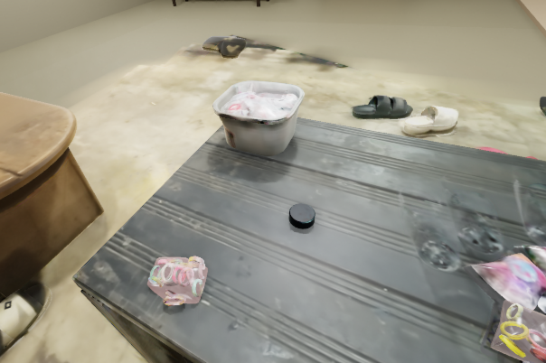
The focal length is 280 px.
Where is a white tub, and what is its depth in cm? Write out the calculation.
Pixel: (269, 141)
Opposite edges: (212, 104), (295, 124)
Span in pixels = √((295 - 212)² + (124 - 104)²) = 85 px
Physical span ≈ 15.7 cm
Distance from the camera = focal length · physical span / span in pixels = 280 · 15.7 / 85 = 51.7 cm
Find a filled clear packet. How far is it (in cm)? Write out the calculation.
Pixel: (184, 287)
Opposite edges: (147, 282), (206, 280)
Span in pixels = √((206 - 147)² + (282 - 280)²) = 59 px
Physical span ≈ 7.3 cm
Distance from the camera = focal length · physical span / span in pixels = 280 · 7.3 / 59 = 34.6 cm
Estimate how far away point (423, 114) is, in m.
1.233
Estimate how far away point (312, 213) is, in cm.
39.1
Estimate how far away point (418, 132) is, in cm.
118.8
